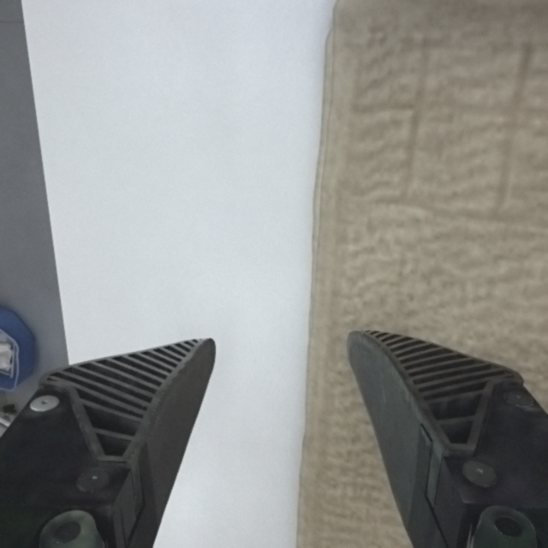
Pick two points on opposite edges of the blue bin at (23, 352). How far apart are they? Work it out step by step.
Physical size ~ 25.6 cm
Edge pixels: (17, 314), (17, 386)
Size in the image = 386 - 314 = 72 px
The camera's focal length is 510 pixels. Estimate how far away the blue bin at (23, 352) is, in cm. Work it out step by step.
Depth = focal length * physical size / size in the image = 510 * 25.6 / 72 = 181.3 cm
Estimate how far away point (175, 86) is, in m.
0.21
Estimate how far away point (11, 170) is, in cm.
158.6
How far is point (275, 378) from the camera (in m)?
0.23
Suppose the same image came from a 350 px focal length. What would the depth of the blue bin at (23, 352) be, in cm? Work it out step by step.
Depth = focal length * physical size / size in the image = 350 * 25.6 / 72 = 124.4 cm
